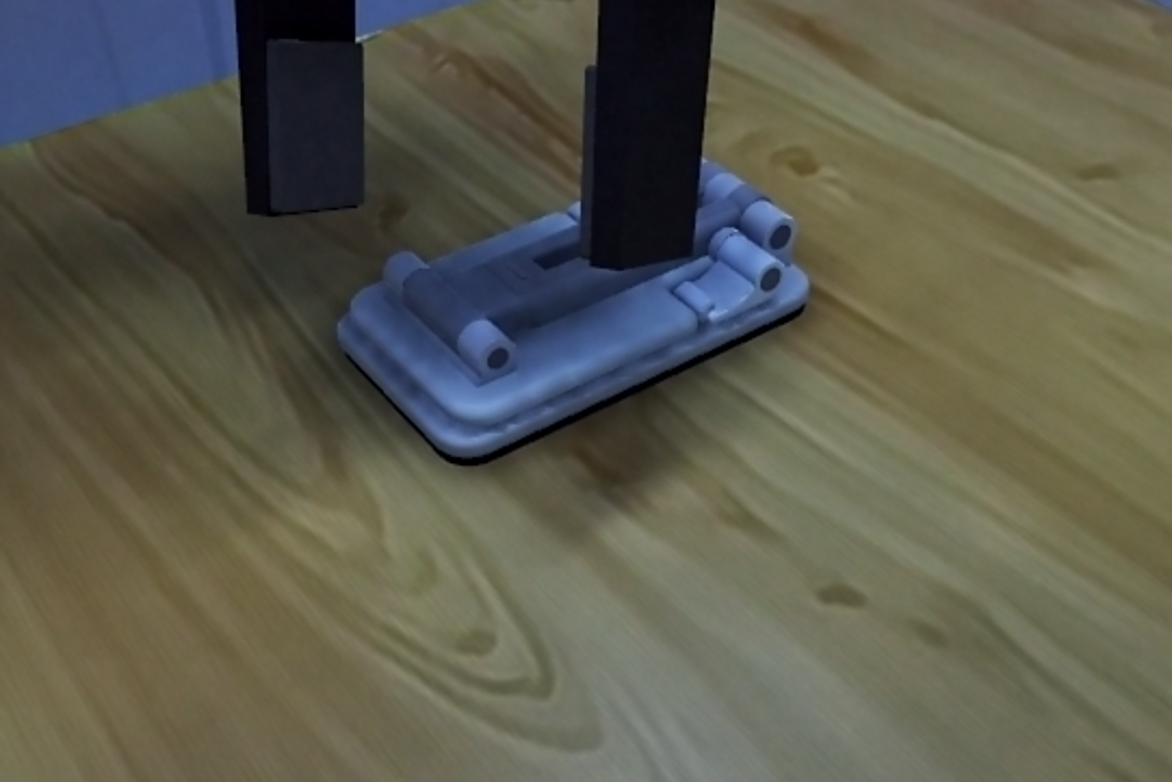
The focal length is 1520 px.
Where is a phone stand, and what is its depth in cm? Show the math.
Pixel: (514, 365)
Edges: (375, 389), (773, 203)
Size in pixels = √((773 - 375)² + (389 - 203)²) = 439 px
Actual size ≈ 11.3 cm
Depth = focal length × actual size / size in pixels = 1520 × 11.3 / 439 = 39.1 cm
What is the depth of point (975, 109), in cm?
47.9
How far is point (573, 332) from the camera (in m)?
0.370
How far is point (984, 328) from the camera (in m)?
0.394
